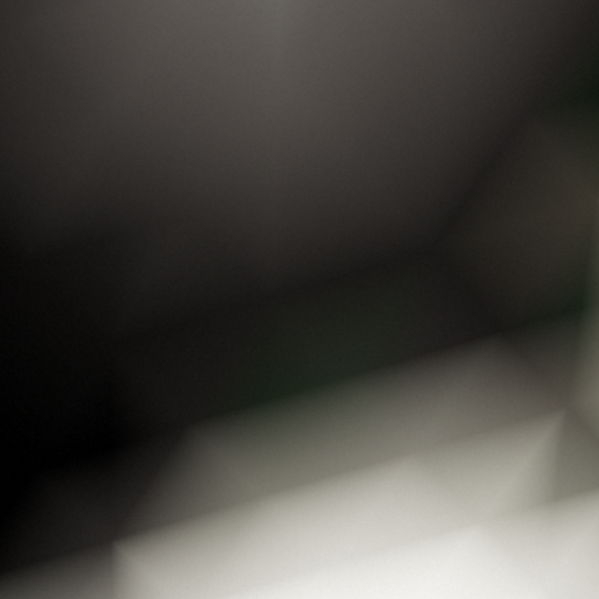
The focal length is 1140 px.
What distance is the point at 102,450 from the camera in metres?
0.220

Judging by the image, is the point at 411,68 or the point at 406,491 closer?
the point at 411,68

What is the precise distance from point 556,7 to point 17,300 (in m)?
0.108

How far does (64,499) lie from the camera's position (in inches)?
8.79

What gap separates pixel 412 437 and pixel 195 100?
0.077 meters

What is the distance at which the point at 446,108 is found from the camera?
0.196 m

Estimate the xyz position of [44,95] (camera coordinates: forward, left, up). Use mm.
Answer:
(194, 43, 35)

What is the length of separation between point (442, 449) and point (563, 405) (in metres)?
0.025

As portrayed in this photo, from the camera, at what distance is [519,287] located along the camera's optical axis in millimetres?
209

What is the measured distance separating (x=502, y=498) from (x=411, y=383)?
32 mm

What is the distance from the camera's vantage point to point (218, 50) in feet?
0.630

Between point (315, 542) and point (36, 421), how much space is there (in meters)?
0.059

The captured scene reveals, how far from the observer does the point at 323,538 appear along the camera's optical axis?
0.748 feet

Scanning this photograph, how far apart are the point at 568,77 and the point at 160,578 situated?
0.125 meters

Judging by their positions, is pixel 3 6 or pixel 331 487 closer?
pixel 3 6

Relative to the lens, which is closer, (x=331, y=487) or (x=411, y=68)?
(x=411, y=68)

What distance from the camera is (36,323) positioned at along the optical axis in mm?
210

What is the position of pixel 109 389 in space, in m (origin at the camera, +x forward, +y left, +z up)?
(0.215, 0.035, -0.017)

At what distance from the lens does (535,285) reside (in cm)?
20.9

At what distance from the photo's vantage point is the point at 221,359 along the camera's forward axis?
0.213 m

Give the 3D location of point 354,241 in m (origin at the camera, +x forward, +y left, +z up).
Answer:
(0.205, -0.010, 0.010)
